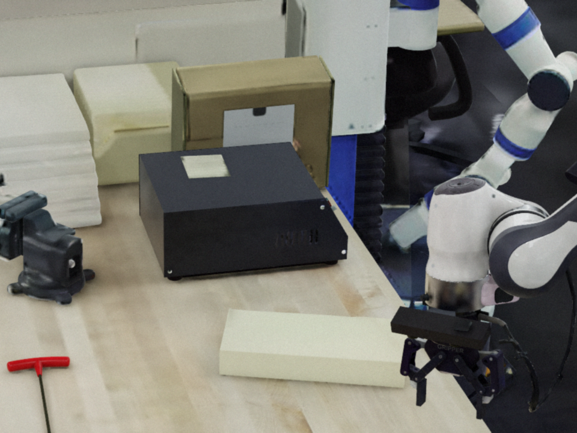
Tell me how far into the scene the bench vise at (64, 264) sits, measured from the camera.
(A) 2.92 m (B) 1.79 m (C) 4.77 m
Answer: (A)
Tell me how far into the scene the pale yellow foam block at (262, 333) sits, measured from the camera.
(A) 2.77 m (B) 1.26 m (C) 13.38 m (D) 6.09 m
Answer: (A)
Tell me how far into the scene the black metal box at (278, 218) sits, measured from the camera.
(A) 3.01 m (B) 5.49 m (C) 18.36 m (D) 10.04 m
Answer: (A)
Tell me how far into the scene point (172, 322) sits, measured from the camera.
(A) 6.11 m (B) 2.89 m
Answer: (B)
